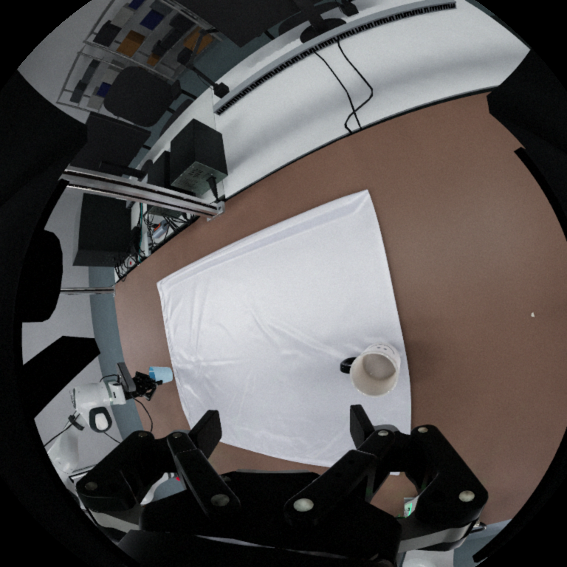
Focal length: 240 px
On the wrist cam picture, point (407, 258) is away from where the fingers aim, vertically, by 17.0 centimetres up.
Right now, the white mug is 39.3 centimetres from the gripper tips.
The fingertips would draw even with point (457, 297) after a forward move of 25.6 centimetres.
